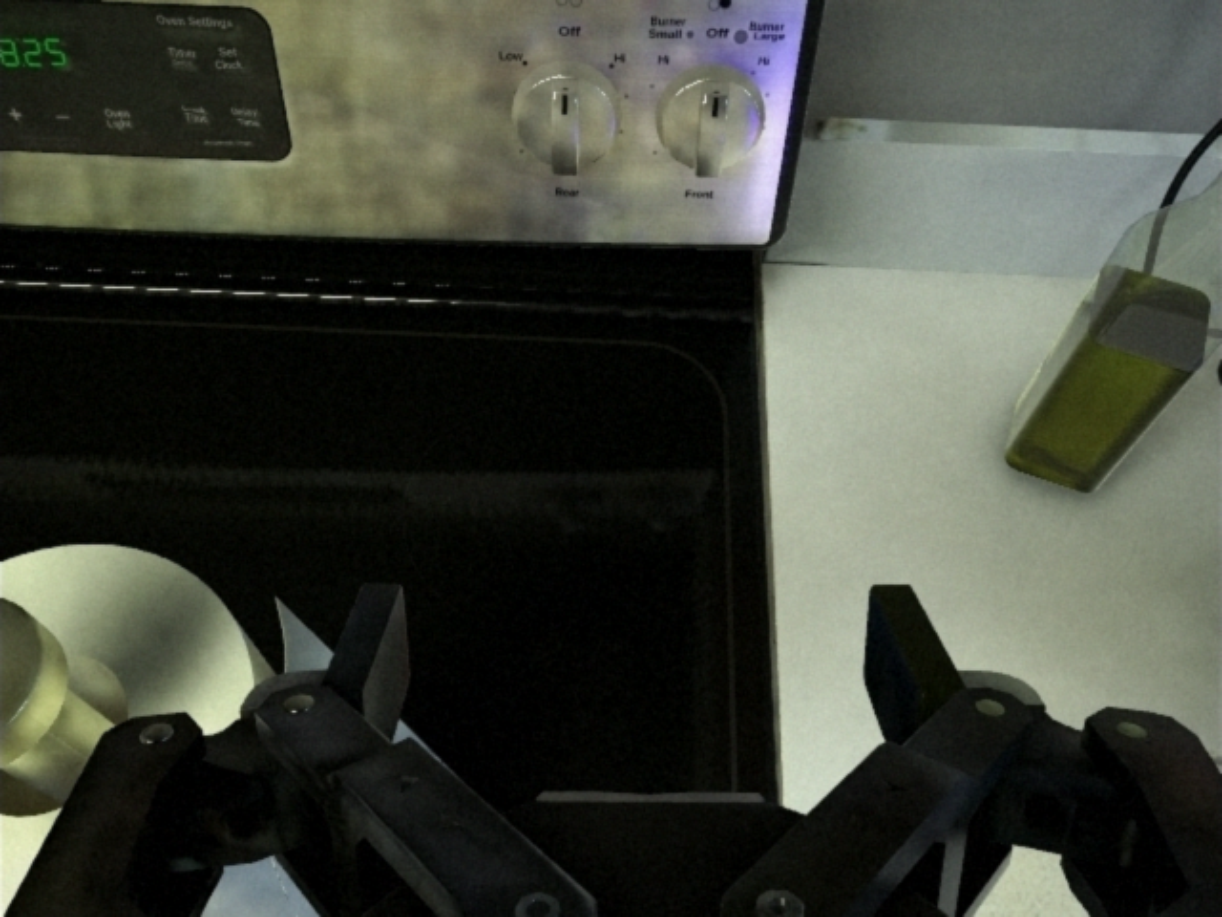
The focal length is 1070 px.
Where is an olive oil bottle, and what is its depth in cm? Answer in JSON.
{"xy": [1106, 405], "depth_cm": 57.1}
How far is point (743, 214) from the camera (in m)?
0.560
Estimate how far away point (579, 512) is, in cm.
62.5
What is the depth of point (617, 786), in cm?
54.7
